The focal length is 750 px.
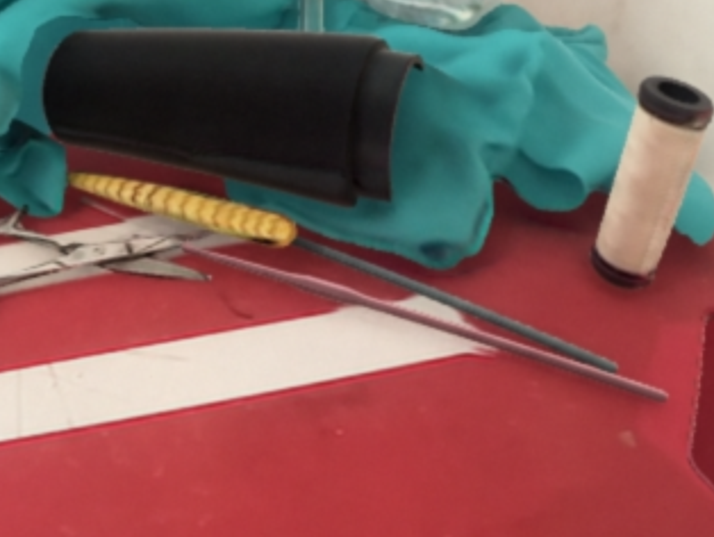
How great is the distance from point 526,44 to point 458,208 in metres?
0.073

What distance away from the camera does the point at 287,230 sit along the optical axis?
19.3 centimetres

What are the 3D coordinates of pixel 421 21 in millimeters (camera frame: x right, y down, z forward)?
(29, -104, 303)

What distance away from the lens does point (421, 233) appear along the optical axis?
7.72 inches

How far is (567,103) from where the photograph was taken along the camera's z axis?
9.46 inches

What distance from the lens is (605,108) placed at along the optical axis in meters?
0.254

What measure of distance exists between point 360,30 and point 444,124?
0.373ft

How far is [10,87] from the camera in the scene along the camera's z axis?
0.654 feet

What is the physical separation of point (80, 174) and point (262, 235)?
0.235ft

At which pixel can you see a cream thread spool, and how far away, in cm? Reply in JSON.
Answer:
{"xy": [649, 176], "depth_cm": 18.4}

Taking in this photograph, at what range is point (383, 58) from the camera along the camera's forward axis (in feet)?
0.612

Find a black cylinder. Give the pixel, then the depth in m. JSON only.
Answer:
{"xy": [223, 112], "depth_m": 0.188}

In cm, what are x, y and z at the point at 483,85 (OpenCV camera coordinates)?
(3.9, -5.7, 22.5)

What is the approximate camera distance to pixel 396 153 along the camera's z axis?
191 mm

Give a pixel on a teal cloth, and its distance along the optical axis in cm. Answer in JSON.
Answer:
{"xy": [12, 155], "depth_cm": 21.1}

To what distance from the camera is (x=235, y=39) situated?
193 millimetres

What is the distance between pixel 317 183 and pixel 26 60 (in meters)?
0.100
